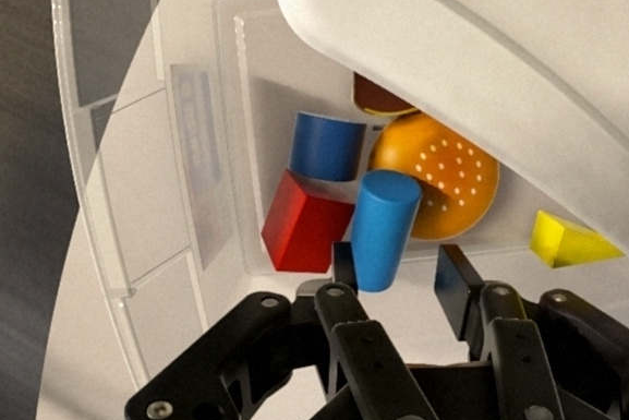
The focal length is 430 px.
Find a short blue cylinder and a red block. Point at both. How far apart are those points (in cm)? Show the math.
Short blue cylinder: at (319, 142), depth ≈ 20.3 cm
Red block: at (321, 213), depth ≈ 19.8 cm
Gap in the image plane ≈ 3.3 cm
Depth gap = 20.3 - 19.8 = 0.5 cm
Straight-line distance = sqrt(gap in the image plane^2 + depth gap^2) = sqrt(3.3^2 + 0.5^2) = 3.3 cm
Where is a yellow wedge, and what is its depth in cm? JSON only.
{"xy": [573, 244], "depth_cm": 20.5}
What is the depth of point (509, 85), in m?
0.09
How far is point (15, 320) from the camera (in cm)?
150.5
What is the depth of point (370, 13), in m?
0.09
